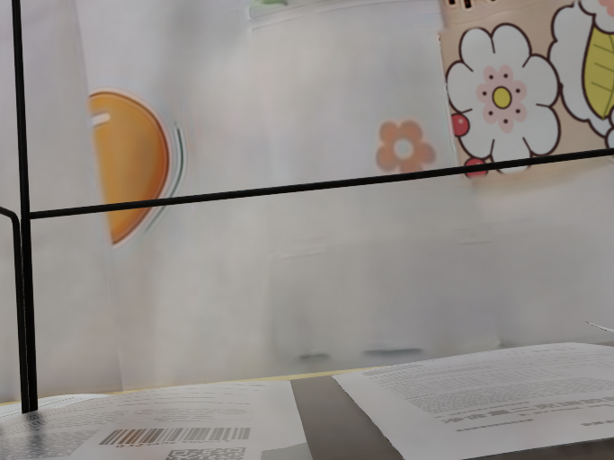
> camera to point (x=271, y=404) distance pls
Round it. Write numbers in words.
Seventeen centimetres.
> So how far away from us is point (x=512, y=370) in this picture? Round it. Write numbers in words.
Seventeen centimetres.
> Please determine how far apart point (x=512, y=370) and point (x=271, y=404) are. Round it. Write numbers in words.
Eight centimetres.
